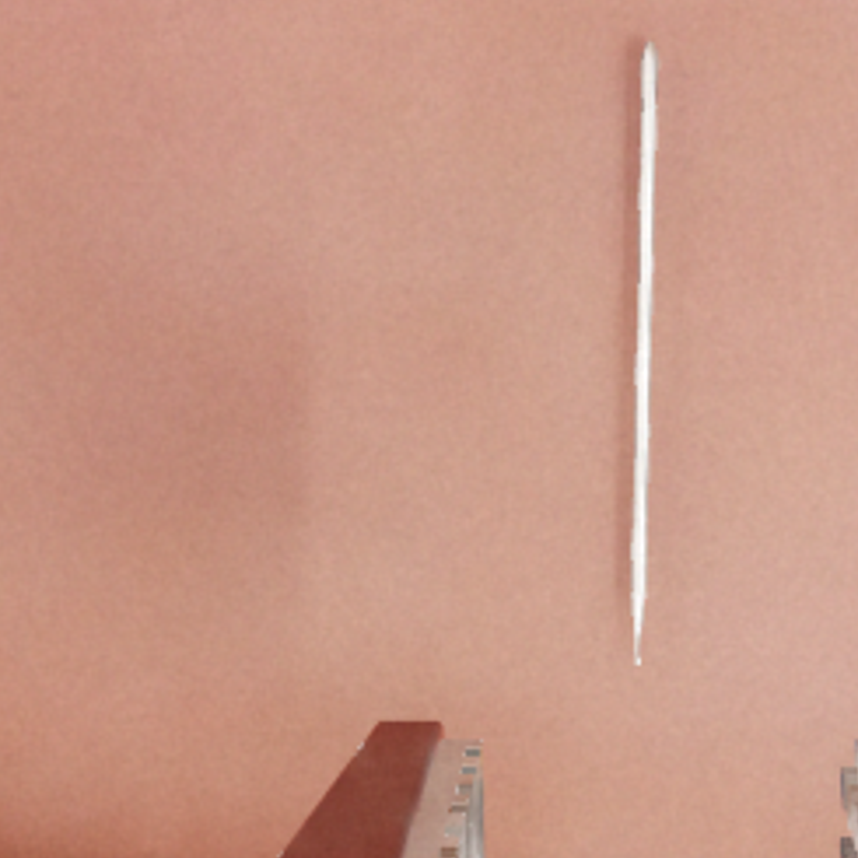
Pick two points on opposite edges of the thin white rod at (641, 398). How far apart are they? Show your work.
Real span ~ 5.9 cm
Opposite edges: (636, 661), (650, 42)
Span in the image = sqrt((650 - 636)**2 + (661 - 42)**2) = 619 px
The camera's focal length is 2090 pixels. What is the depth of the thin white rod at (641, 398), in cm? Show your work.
Depth = focal length * real span / span in the image = 2090 * 5.9 / 619 = 19.9 cm
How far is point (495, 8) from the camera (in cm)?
19.4
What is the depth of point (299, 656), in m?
0.20
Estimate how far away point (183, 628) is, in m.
0.20
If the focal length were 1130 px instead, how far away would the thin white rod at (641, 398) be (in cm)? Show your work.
Depth = focal length * real span / span in the image = 1130 * 5.9 / 619 = 10.8 cm
